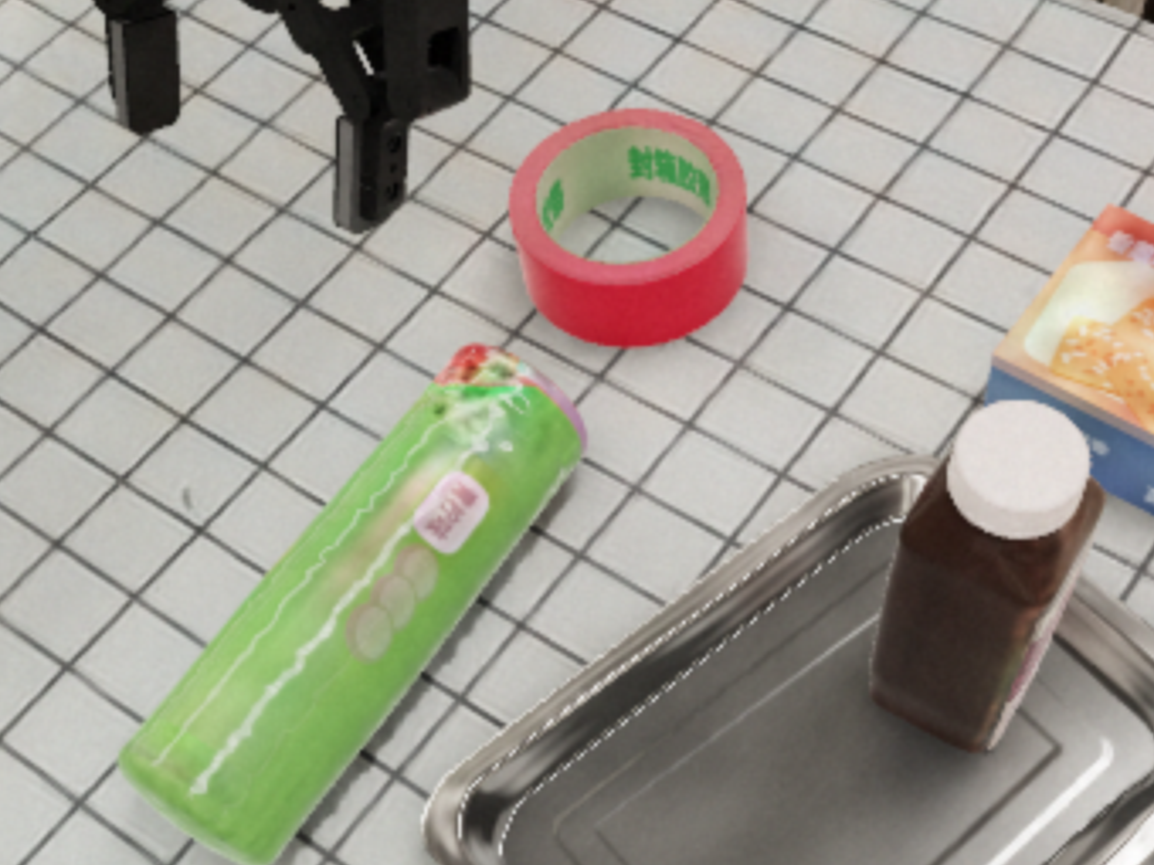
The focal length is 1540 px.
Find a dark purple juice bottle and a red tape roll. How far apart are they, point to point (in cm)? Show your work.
Dark purple juice bottle: at (955, 669), depth ≈ 51.6 cm
Red tape roll: at (666, 286), depth ≈ 64.6 cm
Offset in the image plane ≈ 18.0 cm
Depth offset = 64.6 - 51.6 = 13.0 cm
Straight-line distance = √(offset in the image plane² + depth offset²) = √(18.0² + 13.0²) = 22.2 cm
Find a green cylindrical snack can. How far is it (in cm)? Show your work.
Location: (395, 605)
Opposite edges: (179, 827), (549, 378)
Size in the image = √((549 - 179)² + (827 - 378)²) = 582 px
Real size ≈ 21.2 cm
Depth = focal length × real size / size in the image = 1540 × 21.2 / 582 = 56.1 cm
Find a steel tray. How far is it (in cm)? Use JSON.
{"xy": [745, 842], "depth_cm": 55.6}
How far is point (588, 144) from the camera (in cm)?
68.8
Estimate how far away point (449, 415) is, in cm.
58.4
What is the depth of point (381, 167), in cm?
46.7
